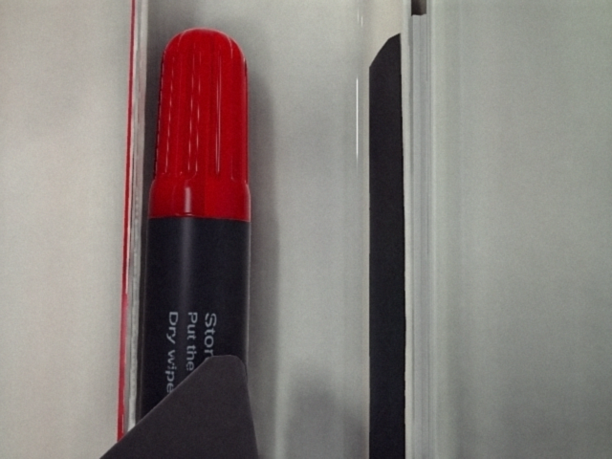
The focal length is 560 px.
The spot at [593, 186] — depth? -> roughly 8.6 cm
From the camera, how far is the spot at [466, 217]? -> roughly 10.2 cm
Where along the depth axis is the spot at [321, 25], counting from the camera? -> roughly 11.7 cm
